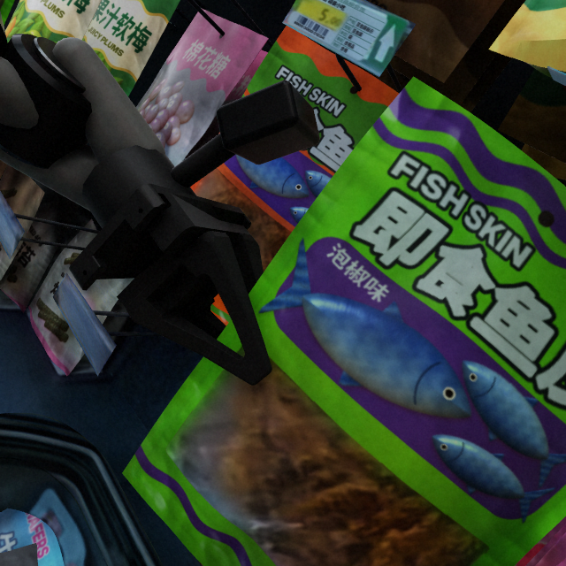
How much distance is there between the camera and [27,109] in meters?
0.225

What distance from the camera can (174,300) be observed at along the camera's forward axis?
23.6 cm

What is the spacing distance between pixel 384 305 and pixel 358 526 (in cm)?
10.7

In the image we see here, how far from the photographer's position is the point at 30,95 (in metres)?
0.224

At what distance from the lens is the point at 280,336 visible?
23.1 centimetres

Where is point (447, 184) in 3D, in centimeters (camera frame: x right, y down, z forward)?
(7.8, -4.7, 20.7)

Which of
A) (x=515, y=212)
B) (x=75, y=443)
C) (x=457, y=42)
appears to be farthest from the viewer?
(x=75, y=443)

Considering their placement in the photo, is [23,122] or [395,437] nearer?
[395,437]

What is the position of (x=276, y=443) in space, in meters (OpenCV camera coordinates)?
(-0.003, 0.084, 0.229)

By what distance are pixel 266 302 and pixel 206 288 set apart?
0.147 ft

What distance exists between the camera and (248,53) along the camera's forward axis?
0.450 meters

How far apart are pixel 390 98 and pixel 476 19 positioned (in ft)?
0.336

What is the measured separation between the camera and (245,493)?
236 millimetres

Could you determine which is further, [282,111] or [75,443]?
[75,443]

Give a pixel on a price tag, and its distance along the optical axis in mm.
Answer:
[72, 310], 453 mm

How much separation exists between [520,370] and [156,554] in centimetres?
34.8

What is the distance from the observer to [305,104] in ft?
0.744

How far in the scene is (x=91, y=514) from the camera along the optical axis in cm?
39.3
